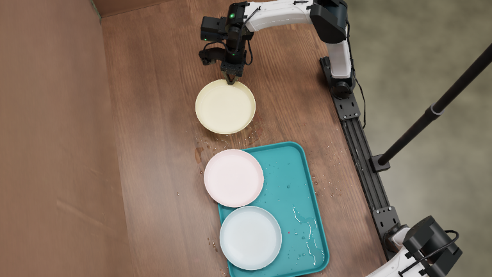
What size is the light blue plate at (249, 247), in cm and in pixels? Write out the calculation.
Actual span ≈ 18.4 cm
Edge pixels: (250, 205), (250, 269)
Span in pixels = 269 − 205 = 64 px
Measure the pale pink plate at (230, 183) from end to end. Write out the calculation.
Actual span ≈ 18.2 cm
Edge pixels: (204, 178), (263, 178)
Span in pixels = 263 − 204 = 59 px
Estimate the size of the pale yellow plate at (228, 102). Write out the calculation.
Actual span ≈ 18.4 cm
Edge pixels: (195, 106), (255, 106)
Span in pixels = 255 − 195 = 60 px
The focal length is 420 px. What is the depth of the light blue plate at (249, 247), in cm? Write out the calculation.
Depth = focal length × actual span ÷ span in pixels = 420 × 18.4 ÷ 64 = 120.7 cm
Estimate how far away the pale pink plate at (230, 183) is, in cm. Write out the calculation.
Depth = focal length × actual span ÷ span in pixels = 420 × 18.2 ÷ 59 = 129.6 cm
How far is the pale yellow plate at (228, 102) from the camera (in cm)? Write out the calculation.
Depth = focal length × actual span ÷ span in pixels = 420 × 18.4 ÷ 60 = 128.8 cm
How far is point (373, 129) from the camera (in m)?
2.175
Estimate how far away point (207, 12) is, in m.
1.531
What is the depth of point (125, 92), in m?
1.420
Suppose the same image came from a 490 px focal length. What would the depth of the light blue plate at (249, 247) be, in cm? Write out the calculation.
Depth = focal length × actual span ÷ span in pixels = 490 × 18.4 ÷ 64 = 140.9 cm
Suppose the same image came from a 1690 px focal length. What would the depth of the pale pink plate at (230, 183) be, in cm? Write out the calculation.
Depth = focal length × actual span ÷ span in pixels = 1690 × 18.2 ÷ 59 = 521.3 cm
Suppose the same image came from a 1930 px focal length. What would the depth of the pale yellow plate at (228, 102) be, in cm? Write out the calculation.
Depth = focal length × actual span ÷ span in pixels = 1930 × 18.4 ÷ 60 = 591.9 cm
